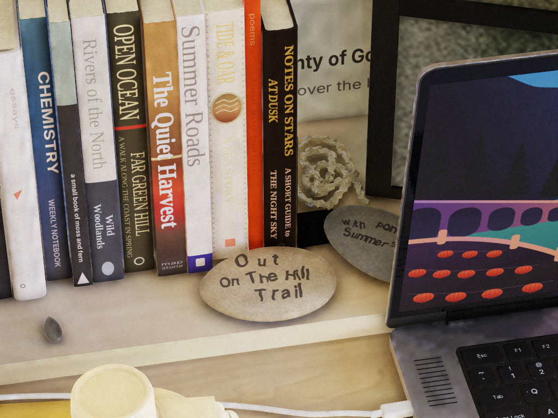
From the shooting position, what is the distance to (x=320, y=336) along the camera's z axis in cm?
121.0

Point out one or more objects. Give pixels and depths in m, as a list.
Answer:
- black book (279, 159): 1.196 m
- white charging cable (352, 412): 1.152 m
- pale written stone (242, 286): 1.206 m

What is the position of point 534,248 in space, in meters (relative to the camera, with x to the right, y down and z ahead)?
(0.161, 0.025, 1.167)

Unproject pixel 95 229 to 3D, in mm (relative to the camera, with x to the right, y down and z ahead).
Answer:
(-119, 14, 1201)

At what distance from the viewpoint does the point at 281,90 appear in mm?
1157

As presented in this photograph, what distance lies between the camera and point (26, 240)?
1.186 meters

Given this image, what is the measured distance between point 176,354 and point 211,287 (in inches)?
1.97

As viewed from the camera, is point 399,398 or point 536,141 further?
point 399,398

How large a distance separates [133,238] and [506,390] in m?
0.264

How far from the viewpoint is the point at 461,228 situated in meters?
1.137

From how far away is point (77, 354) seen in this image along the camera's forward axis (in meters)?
1.180

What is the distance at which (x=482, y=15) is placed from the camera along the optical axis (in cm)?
118.2

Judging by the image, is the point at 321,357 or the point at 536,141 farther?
the point at 321,357

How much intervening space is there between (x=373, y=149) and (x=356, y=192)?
45 mm

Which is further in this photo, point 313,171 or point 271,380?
point 313,171

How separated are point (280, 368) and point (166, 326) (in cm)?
7.9

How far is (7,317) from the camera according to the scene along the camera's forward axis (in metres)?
1.207

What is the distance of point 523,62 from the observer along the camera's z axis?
1027 mm
